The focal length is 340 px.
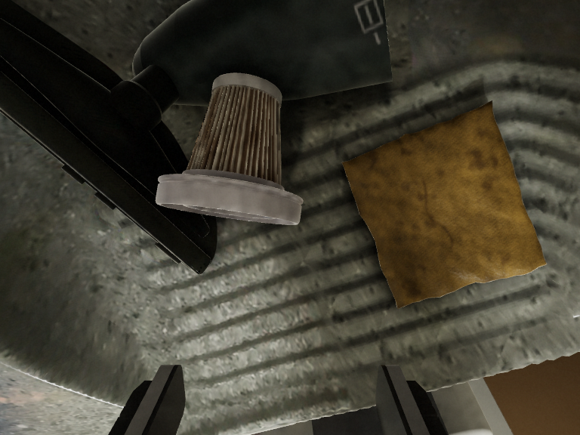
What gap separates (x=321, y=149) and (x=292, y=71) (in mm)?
70

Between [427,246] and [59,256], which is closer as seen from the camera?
[427,246]

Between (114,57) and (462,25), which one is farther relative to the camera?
(114,57)

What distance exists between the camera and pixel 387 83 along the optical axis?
275 mm

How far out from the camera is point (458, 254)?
265 millimetres

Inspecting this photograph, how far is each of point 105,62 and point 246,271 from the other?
0.745 ft

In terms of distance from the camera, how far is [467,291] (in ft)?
0.938

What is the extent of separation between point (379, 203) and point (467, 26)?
0.148 m

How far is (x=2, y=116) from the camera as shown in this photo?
0.858 ft

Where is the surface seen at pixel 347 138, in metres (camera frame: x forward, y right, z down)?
(0.278, 0.047, -0.065)

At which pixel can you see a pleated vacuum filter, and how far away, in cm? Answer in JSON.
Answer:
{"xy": [251, 186], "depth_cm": 19.8}

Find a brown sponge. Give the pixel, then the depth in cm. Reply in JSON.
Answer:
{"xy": [472, 231], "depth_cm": 26.2}

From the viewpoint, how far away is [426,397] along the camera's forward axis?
11.5cm

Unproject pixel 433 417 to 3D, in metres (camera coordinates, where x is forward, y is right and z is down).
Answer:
(0.108, 0.045, 0.063)

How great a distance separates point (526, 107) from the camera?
0.820ft

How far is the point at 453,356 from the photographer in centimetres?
28.6

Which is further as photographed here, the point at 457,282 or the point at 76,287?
the point at 76,287

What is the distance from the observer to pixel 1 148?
0.263m

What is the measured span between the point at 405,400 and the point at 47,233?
30.9 centimetres
